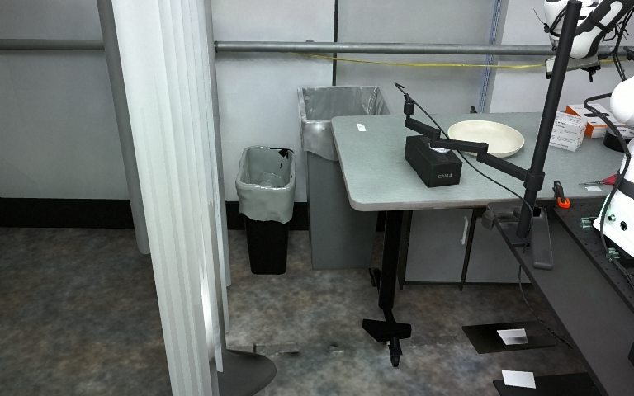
From where this photo was taken, how far away is the black waste bin @ (273, 187) in m?
2.40 m

Figure out whether the point at (53, 40) or the point at (605, 265) is nearer the camera.
the point at (605, 265)

is the point at (255, 205) behind the point at (574, 295) depth-wise
(yes/no)
yes

What's the camera's distance to the point at (447, 256) in m?
2.49 m

Relative to the camera, is the point at (442, 175) farther off than the point at (315, 184)? (yes/no)
no

Now find how far the black waste bin @ (273, 187) is from the point at (442, 175). [m]
0.80 m

